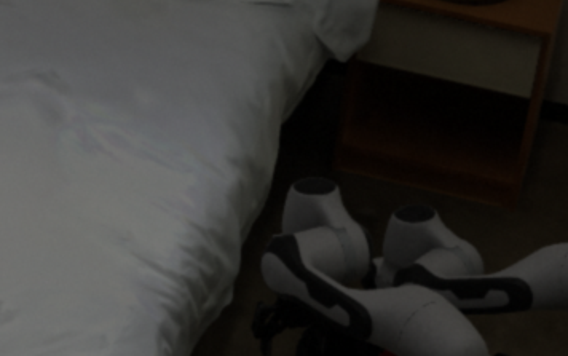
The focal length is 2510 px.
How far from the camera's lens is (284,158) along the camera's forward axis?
5370 mm

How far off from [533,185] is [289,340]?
813 millimetres

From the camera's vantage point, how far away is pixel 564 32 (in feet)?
18.046

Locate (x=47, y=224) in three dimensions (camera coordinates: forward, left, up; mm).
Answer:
(4099, 386, -75)

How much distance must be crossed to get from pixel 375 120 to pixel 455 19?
1.330ft

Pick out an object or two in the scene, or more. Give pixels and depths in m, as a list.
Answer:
- nightstand drawer (406, 50): 5.152 m

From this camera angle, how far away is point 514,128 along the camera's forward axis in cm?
544.6

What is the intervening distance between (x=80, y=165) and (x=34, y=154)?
0.081 m

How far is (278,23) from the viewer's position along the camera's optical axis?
4765 mm

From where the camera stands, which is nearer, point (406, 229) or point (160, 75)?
point (406, 229)

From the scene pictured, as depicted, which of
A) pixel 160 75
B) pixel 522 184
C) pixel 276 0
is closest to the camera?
pixel 160 75

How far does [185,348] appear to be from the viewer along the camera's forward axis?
4.136 meters

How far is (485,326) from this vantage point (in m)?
4.952

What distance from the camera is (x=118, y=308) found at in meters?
3.946

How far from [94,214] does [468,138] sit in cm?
142.3

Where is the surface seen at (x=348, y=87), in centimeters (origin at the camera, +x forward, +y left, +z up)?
(523.5, -13.5, 19.0)

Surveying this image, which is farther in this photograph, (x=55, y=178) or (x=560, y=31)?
(x=560, y=31)

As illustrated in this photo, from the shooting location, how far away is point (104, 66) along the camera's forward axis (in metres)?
4.505
